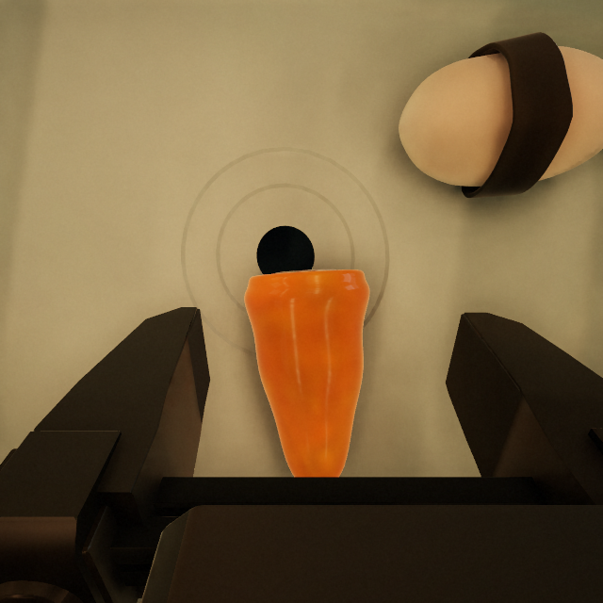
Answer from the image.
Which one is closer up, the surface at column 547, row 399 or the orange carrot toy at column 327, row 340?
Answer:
The surface at column 547, row 399
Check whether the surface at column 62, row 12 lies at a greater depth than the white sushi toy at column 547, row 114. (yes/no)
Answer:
Yes
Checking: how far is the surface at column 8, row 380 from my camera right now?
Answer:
12.1 cm
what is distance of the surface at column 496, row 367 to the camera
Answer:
7.0 cm
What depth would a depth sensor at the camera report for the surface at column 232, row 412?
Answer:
12.2 cm
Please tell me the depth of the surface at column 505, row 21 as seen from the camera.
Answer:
12.2 cm
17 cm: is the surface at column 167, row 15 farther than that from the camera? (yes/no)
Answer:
No
